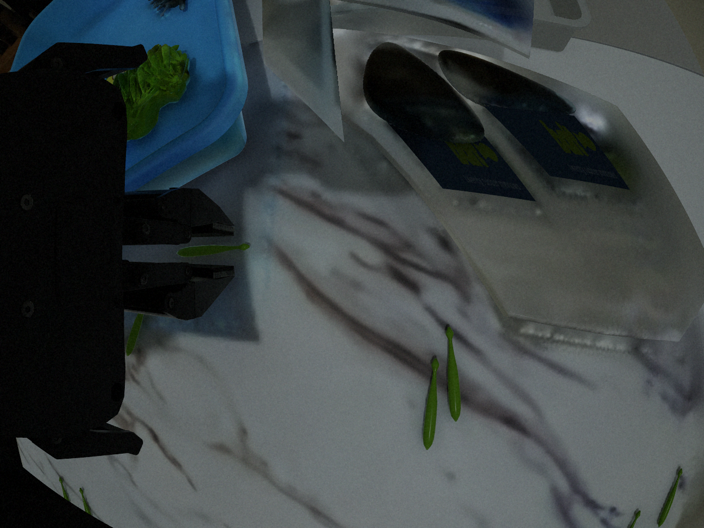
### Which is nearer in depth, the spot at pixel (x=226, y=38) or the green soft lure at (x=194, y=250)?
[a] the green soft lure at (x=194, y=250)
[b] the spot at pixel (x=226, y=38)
[b] the spot at pixel (x=226, y=38)

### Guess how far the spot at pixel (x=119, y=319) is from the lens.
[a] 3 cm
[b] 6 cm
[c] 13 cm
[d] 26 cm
[b] 6 cm

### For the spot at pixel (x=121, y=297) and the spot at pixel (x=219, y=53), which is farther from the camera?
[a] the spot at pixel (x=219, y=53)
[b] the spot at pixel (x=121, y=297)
[a] the spot at pixel (x=219, y=53)

